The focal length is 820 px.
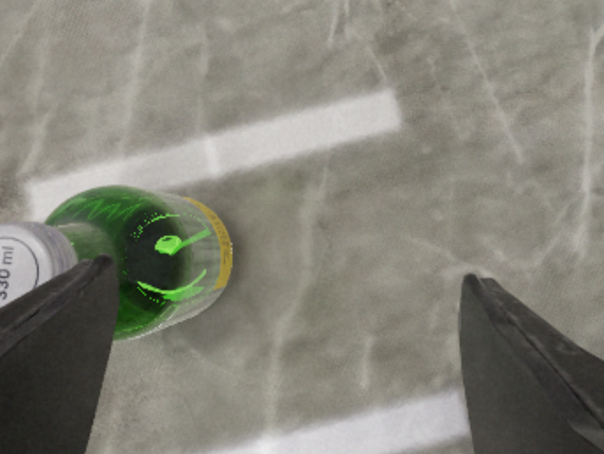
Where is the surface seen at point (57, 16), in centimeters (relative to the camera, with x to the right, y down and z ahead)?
(-13.1, -11.3, 43.3)

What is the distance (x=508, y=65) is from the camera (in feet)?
1.336

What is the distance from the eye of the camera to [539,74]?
0.406m

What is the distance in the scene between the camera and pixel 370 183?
41.4 centimetres

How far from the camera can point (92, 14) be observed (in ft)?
1.413

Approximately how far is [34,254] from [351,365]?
0.214m

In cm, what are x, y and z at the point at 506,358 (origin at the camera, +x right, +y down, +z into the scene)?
(2.7, 1.7, 11.0)

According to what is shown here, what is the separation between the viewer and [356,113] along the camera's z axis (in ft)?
1.362

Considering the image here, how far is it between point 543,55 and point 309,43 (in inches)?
4.70

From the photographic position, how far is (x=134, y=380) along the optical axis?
425 millimetres

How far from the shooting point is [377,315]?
41.3 centimetres

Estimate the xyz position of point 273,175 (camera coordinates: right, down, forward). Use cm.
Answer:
(-1.4, -2.7, 41.9)

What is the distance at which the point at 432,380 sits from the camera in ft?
1.344

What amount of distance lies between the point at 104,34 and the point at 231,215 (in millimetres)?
118

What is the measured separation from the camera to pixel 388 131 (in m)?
0.413
